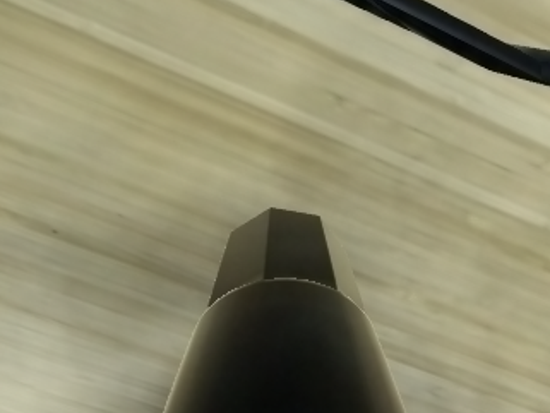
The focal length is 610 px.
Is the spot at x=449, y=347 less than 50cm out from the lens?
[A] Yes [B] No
A
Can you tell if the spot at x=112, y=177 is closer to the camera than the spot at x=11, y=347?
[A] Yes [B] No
A
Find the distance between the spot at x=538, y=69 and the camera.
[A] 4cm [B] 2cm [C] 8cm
C
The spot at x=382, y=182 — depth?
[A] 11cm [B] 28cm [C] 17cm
B
